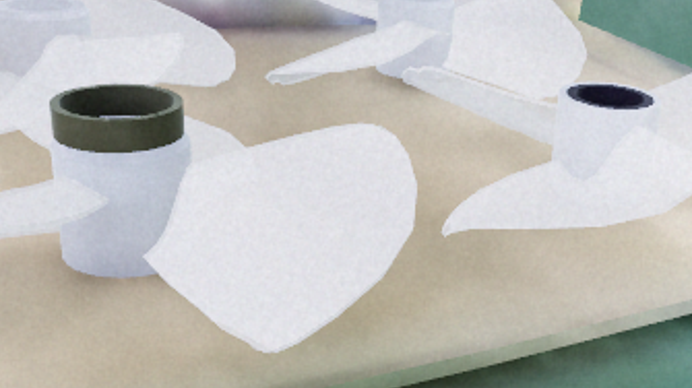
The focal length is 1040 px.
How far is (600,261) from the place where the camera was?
0.260 m

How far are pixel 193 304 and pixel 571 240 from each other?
10.0 cm

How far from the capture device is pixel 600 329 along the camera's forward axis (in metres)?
0.229

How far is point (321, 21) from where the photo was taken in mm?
509

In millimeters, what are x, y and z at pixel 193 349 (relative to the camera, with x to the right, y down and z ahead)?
(-31, 32, 218)

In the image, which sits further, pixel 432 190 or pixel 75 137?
pixel 432 190

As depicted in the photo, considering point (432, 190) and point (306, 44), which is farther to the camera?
point (306, 44)

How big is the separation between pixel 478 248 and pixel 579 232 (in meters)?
0.032

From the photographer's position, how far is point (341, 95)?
1.301 feet

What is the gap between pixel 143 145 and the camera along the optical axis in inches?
9.43

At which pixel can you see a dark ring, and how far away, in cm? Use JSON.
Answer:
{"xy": [98, 131], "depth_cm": 23.6}

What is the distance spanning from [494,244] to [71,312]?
10.4cm

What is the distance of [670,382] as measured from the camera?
8.82 inches

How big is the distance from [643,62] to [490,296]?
0.853ft

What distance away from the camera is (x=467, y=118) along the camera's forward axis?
374mm

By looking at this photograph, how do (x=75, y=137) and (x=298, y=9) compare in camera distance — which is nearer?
(x=75, y=137)

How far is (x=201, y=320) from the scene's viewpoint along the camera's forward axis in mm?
229

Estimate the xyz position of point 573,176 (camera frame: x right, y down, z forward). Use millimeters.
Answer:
(66, -5, 296)

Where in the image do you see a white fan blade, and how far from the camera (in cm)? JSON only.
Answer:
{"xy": [350, 201], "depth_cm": 24.2}
